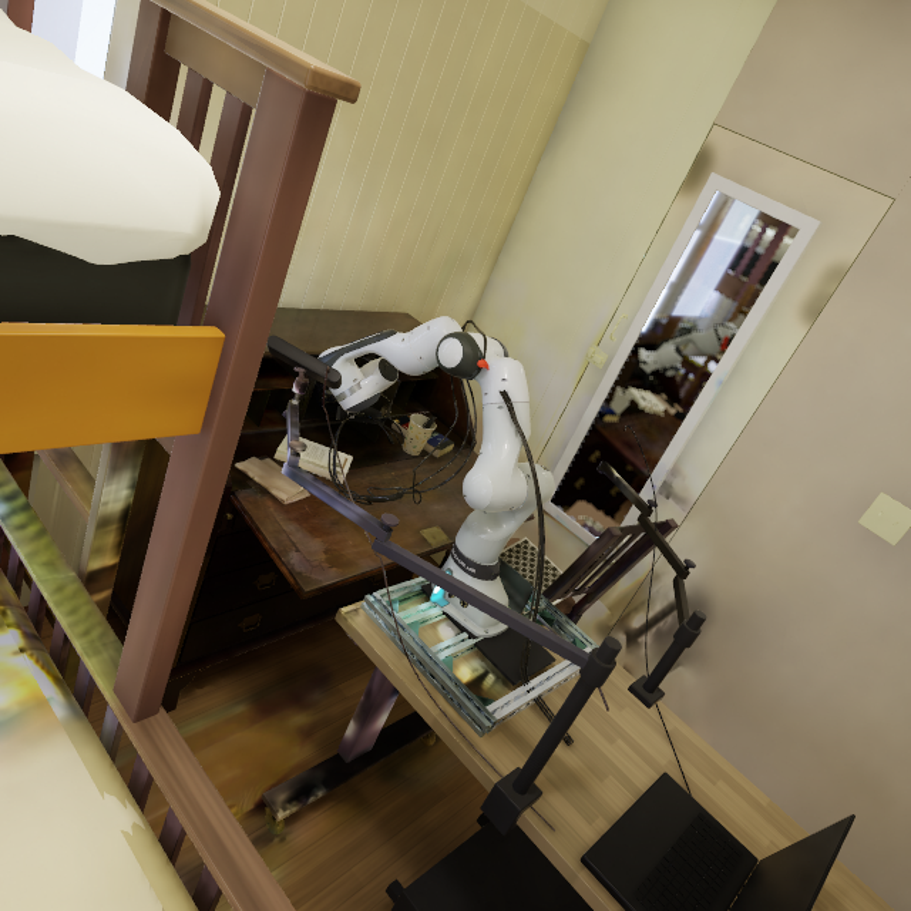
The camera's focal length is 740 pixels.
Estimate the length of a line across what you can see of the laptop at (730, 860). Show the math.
Physical size ≈ 38.5 cm
Edges: (605, 832), (825, 882)
Size in the image = sqrt((825 - 605)^2 + (882 - 832)^2) = 226 px
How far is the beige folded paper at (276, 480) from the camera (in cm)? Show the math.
Physical size ≈ 18.6 cm
Edges: (247, 459), (301, 499)
Size in the image = sqrt((301 - 247)^2 + (499 - 459)^2) = 67 px
Distance from the camera = focal length * physical size / size in the image = 740 * 18.6 / 67 = 205.4 cm
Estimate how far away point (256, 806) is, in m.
2.041
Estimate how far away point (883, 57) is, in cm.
203.8
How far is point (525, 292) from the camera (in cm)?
287.2
